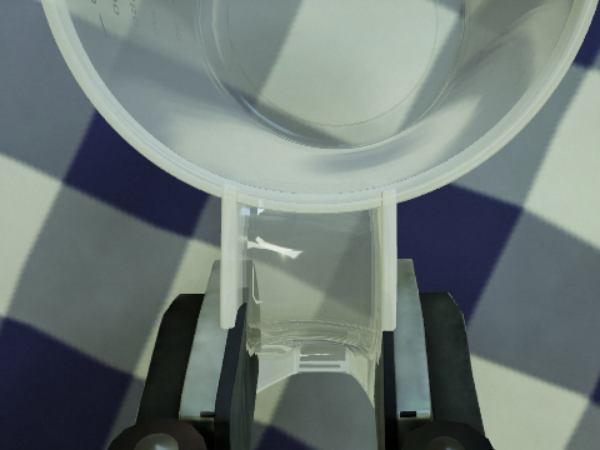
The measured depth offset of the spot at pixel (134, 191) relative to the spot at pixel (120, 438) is 4.9 inches.
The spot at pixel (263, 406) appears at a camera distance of 9.1 inches.
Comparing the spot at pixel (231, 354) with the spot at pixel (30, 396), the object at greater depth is the spot at pixel (30, 396).
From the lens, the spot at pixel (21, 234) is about 9.0 inches away.
